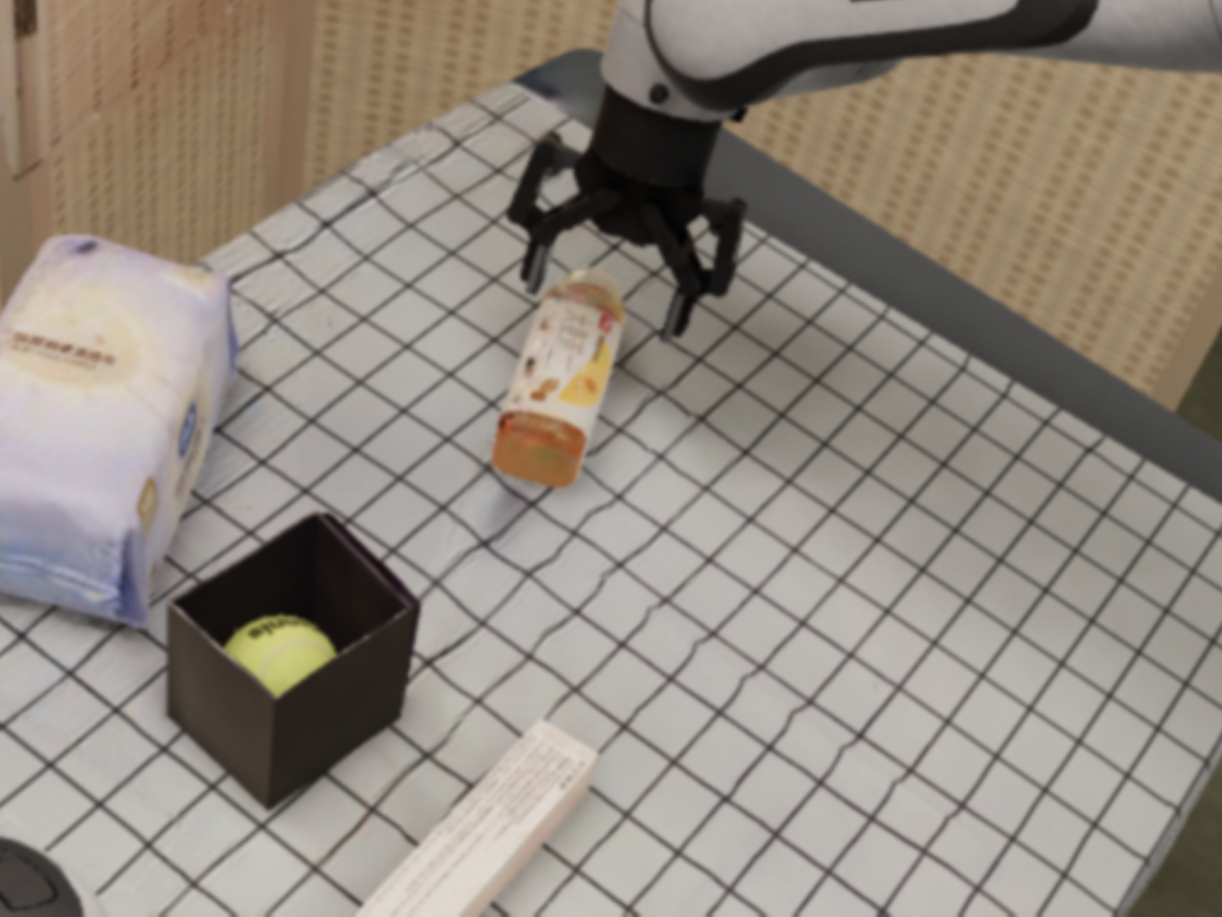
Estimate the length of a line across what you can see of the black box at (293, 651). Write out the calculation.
Real size ≈ 15.2 cm
Opposite edges: (183, 731), (397, 577)
Size in pixels = √((397 − 183)² + (731 − 577)²) = 264 px
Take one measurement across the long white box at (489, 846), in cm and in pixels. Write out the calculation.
Real size ≈ 5.1 cm
Opposite edges: (452, 811), (516, 872)
Size in pixels = √((516 − 452)² + (872 − 811)²) = 88 px
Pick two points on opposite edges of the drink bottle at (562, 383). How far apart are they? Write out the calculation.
Real size ≈ 6.0 cm
Opposite edges: (516, 369), (603, 396)
Size in pixels = √((603 − 516)² + (396 − 369)²) = 91 px
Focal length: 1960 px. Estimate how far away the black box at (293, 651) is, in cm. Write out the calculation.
Distance = focal length × real size ÷ size in pixels = 1960 × 15.2 ÷ 264 = 112.8 cm
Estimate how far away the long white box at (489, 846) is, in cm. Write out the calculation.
Distance = focal length × real size ÷ size in pixels = 1960 × 5.1 ÷ 88 = 113.6 cm
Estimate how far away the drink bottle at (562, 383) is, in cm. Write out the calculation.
Distance = focal length × real size ÷ size in pixels = 1960 × 6.0 ÷ 91 = 129.2 cm
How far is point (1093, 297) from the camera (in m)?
1.950
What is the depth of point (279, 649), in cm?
108.5
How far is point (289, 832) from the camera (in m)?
1.085
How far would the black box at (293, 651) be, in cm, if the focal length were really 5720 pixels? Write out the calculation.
Distance = focal length × real size ÷ size in pixels = 5720 × 15.2 ÷ 264 = 329.3 cm
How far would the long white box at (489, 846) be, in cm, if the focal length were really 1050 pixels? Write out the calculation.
Distance = focal length × real size ÷ size in pixels = 1050 × 5.1 ÷ 88 = 60.9 cm
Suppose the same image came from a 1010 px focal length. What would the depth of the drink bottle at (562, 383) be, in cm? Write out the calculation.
Distance = focal length × real size ÷ size in pixels = 1010 × 6.0 ÷ 91 = 66.6 cm
